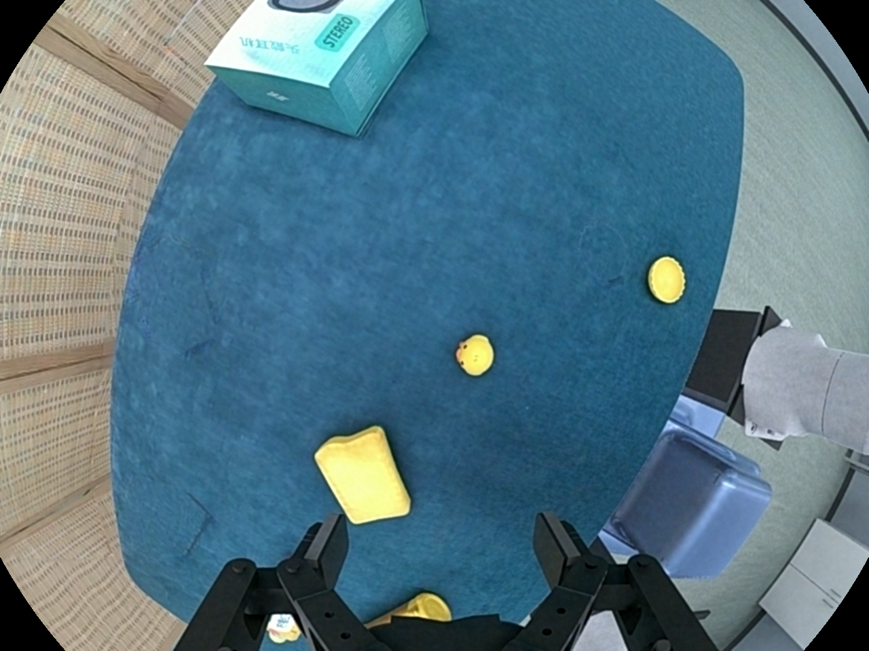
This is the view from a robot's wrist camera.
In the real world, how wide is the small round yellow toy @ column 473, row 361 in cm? Roughly 3.1 centimetres.
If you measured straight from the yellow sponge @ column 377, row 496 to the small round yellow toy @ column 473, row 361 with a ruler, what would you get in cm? Roughly 17.0 centimetres.
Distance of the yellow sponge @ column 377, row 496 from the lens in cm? Roughly 31.2 centimetres.
